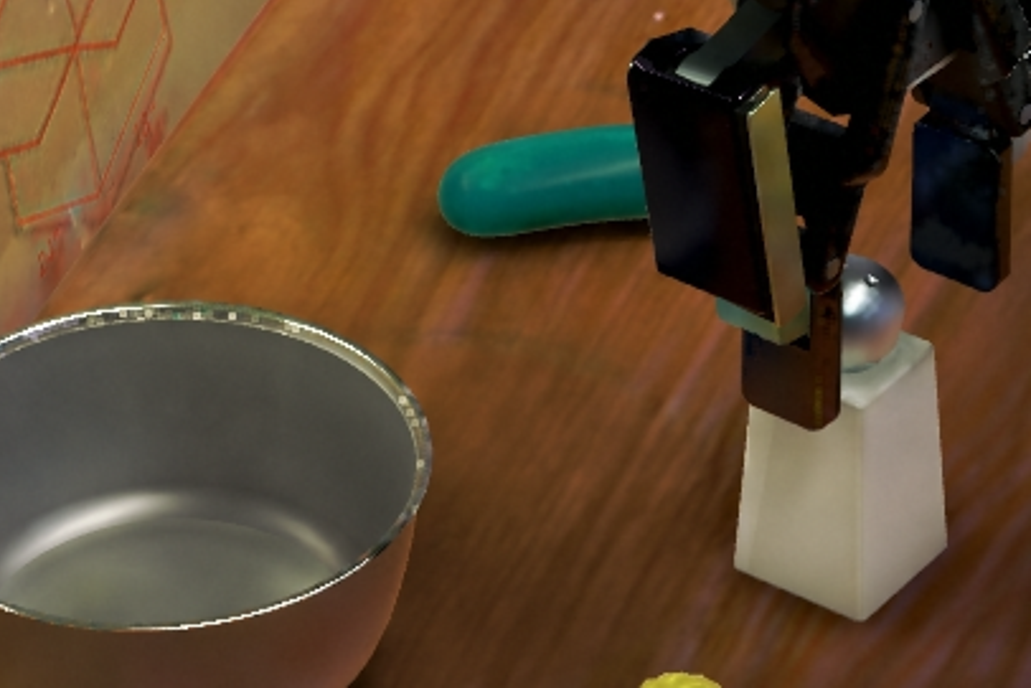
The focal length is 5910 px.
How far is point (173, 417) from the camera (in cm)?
133.1
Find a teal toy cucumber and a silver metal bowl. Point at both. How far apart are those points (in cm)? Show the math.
Teal toy cucumber: at (557, 163), depth ≈ 141.3 cm
Silver metal bowl: at (196, 432), depth ≈ 133.1 cm
Offset across the image ≈ 10.6 cm
Depth offset = 141.3 − 133.1 = 8.2 cm
Total distance = √(offset across the image² + depth offset²) = √(10.6² + 8.2²) = 13.4 cm
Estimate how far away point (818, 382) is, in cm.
123.7
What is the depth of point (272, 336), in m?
1.315
